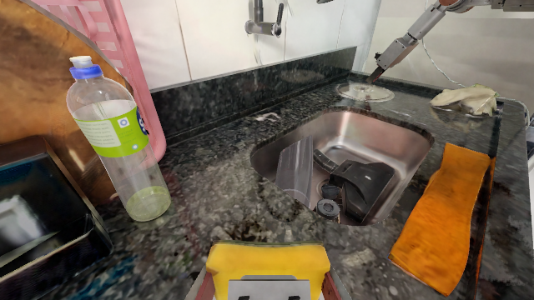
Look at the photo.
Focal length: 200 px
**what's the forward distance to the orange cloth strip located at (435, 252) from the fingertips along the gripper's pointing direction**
117 mm

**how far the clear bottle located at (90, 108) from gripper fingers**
237 mm

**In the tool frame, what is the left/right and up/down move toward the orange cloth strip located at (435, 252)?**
right 228 mm, down 52 mm

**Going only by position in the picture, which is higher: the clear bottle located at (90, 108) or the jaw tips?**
the clear bottle located at (90, 108)

